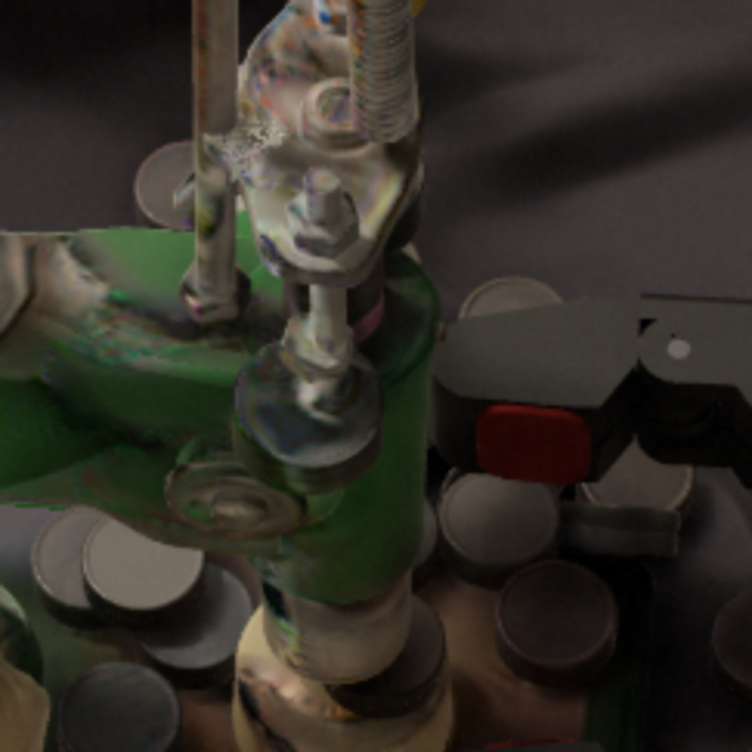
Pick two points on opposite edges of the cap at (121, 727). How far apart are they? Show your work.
True size ≈ 3.3 cm
Opposite edges: (55, 727), (182, 727)
Apparent size = 182 - 55 = 127 px
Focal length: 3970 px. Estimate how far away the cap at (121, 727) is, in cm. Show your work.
Depth = focal length · true size / apparent size = 3970 · 3.3 / 127 = 103.2 cm
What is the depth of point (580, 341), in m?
1.04
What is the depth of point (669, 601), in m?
1.12
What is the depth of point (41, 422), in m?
0.92
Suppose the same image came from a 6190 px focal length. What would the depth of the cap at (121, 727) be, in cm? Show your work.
Depth = focal length · true size / apparent size = 6190 · 3.3 / 127 = 160.8 cm
